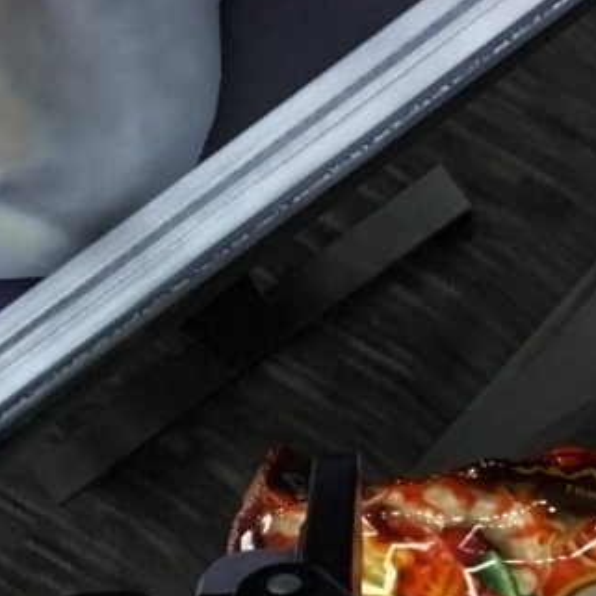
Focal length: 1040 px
Estimate the camera's range to the surface at column 411, row 400. Answer: about 1.24 m
Can you tell me which is farther away, the surface at column 299, row 349 or the surface at column 112, row 95? Answer: the surface at column 299, row 349
How far from the camera would you say the surface at column 179, row 223 is? Answer: about 0.35 m
What's the distance from my viewpoint to the surface at column 162, row 45? Answer: about 0.33 m
How much distance lies between the surface at column 112, row 95 and the surface at column 162, row 45, point to point? Answer: about 0.03 m
What is the Euclidean distance between the surface at column 299, row 349 and the surface at column 179, row 223? Answer: about 0.93 m
